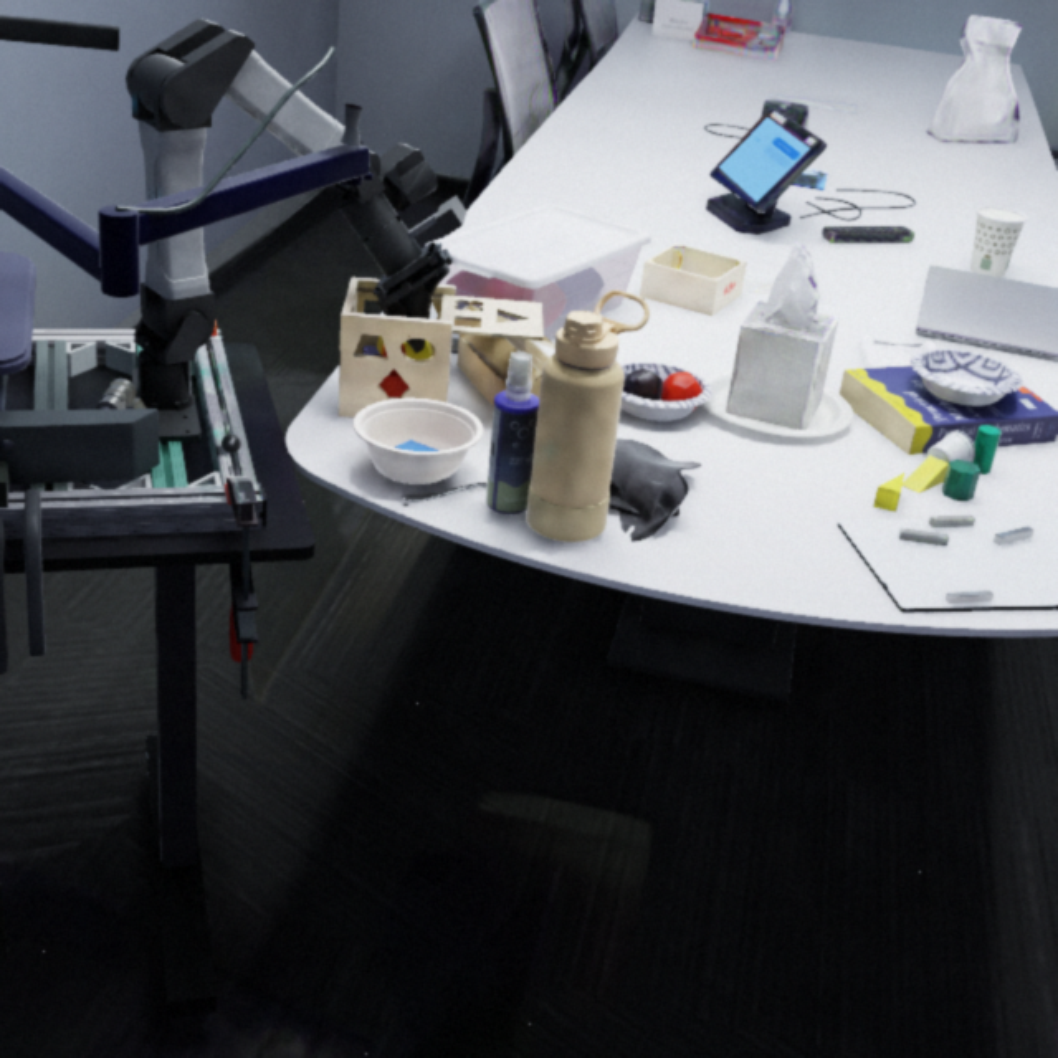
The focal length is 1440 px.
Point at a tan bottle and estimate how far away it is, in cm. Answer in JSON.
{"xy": [574, 415], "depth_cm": 155.0}
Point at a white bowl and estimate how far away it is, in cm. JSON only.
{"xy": [440, 420], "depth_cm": 178.5}
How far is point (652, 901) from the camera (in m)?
2.191
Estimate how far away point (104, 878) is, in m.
2.129
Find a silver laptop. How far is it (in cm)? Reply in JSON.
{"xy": [1030, 324], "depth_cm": 237.1}
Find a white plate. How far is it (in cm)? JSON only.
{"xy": [830, 417], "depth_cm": 200.0}
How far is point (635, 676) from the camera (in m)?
2.712
